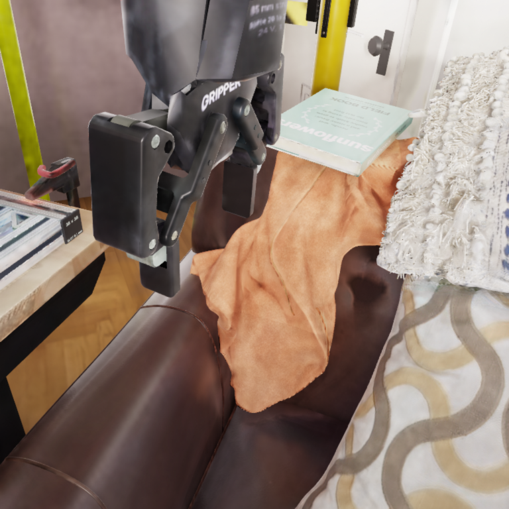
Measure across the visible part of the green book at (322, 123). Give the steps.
Actual size ≈ 16.4 cm
Endpoints: (286, 111), (389, 145)
Size in the image = √((389 - 286)² + (145 - 111)²) = 108 px
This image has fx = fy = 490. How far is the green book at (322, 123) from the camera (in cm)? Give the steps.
Distance = focal length × actual size / size in the image = 490 × 16.4 / 108 = 74.4 cm
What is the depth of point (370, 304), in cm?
72.1
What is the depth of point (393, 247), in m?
0.547
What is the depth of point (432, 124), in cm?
65.4
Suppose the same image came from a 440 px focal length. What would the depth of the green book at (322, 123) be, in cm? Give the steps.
Distance = focal length × actual size / size in the image = 440 × 16.4 / 108 = 66.8 cm
